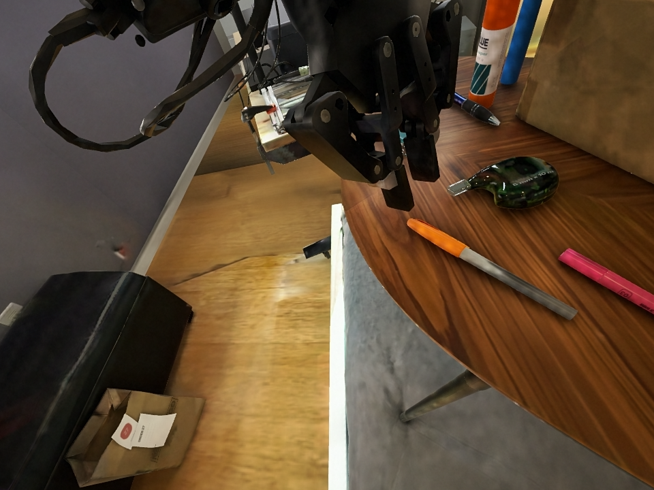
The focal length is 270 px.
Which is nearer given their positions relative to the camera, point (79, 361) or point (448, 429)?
point (448, 429)

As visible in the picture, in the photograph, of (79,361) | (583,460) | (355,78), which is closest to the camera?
(355,78)

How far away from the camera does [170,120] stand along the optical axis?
0.589ft

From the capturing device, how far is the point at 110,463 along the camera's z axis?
788mm

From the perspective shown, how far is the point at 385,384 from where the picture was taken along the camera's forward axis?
1.985ft

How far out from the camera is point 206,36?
0.626ft

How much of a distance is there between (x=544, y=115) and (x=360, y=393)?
0.60 meters

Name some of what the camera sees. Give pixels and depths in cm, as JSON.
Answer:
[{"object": "blue marker", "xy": [520, 37], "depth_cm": 28.0}, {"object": "orange glue stick", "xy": [492, 65], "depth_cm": 26.9}, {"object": "paper bag", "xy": [114, 442], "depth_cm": 79.5}]

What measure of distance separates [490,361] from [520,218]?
0.12 metres

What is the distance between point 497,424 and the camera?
0.51m

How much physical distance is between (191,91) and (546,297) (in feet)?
0.77

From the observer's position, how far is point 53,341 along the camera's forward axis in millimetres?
934

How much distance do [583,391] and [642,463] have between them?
0.03m

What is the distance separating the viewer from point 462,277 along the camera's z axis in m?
0.20

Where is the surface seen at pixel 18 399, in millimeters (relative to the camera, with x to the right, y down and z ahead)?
(-945, 474, 833)

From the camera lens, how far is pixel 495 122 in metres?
0.28

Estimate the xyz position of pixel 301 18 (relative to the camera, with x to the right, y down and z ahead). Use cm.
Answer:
(-1.1, -10.3, 12.1)

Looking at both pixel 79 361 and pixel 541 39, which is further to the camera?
pixel 79 361
